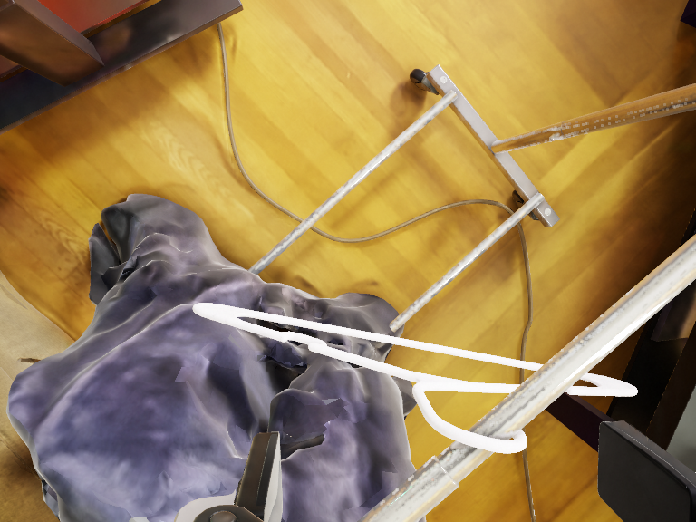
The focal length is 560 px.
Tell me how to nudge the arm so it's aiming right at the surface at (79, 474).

0.212 m to the left, 0.132 m down.

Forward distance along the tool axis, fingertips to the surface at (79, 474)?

Approx. 0.245 m.

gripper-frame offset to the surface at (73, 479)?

0.214 m to the left, 0.133 m down, 0.240 m forward.

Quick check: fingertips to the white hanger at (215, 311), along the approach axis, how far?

Approx. 0.340 m.

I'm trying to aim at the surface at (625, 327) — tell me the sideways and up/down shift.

0.131 m to the right, 0.002 m up.

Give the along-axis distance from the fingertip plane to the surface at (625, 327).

Approx. 0.133 m.

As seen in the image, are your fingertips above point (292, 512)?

Yes.

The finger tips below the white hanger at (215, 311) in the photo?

Yes.

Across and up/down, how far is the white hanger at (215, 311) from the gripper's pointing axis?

0.128 m to the left, 0.030 m down.

